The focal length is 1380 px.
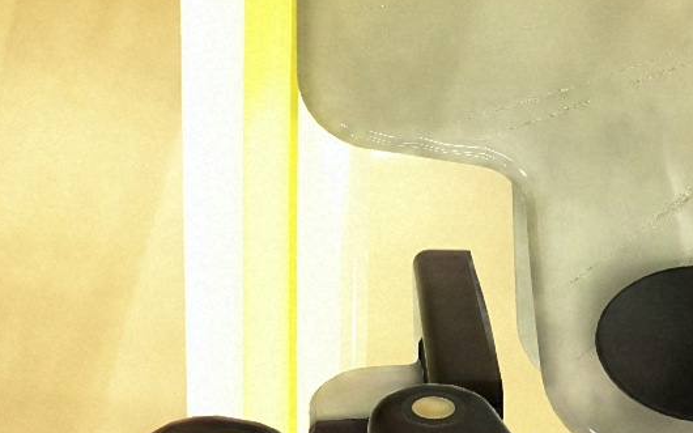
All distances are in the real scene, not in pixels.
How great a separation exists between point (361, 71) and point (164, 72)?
0.130ft

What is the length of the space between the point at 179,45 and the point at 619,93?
6.4cm

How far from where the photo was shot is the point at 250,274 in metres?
0.16

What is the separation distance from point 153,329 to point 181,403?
13 mm

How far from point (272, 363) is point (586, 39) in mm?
58

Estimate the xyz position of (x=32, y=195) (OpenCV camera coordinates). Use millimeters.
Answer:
(-46, -3, 203)

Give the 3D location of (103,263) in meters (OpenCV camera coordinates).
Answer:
(-0.036, 0.007, 0.207)

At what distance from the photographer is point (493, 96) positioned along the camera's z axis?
0.17 metres

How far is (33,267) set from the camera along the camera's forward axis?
20.8 cm

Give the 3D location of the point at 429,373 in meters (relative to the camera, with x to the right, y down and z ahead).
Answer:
(0.008, 0.016, 0.140)

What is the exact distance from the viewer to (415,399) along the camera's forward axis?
0.13 meters

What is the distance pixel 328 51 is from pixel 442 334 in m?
0.04

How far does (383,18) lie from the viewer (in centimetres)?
16.8

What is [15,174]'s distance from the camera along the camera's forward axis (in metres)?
0.20

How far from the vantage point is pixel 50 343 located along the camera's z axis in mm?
213

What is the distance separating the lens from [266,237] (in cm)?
16.7

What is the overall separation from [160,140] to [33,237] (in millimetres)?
25

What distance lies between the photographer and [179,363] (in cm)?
21.4
